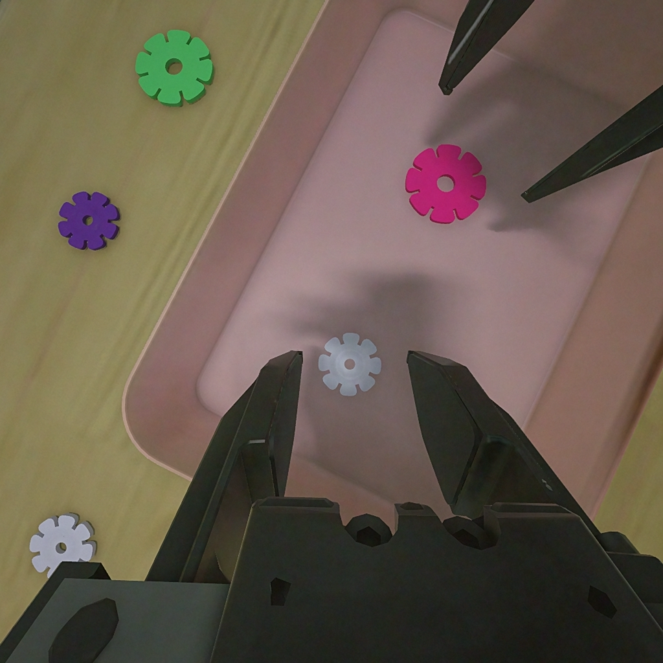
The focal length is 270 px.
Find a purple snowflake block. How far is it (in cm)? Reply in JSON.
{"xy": [65, 229], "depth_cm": 14.5}
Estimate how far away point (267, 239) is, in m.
0.142
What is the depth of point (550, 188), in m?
0.099
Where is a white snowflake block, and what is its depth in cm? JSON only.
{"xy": [78, 546], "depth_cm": 13.8}
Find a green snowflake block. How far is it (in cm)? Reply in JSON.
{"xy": [149, 81], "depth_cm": 14.8}
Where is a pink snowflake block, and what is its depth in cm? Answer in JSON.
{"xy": [439, 199], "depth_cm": 14.2}
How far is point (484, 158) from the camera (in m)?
0.145
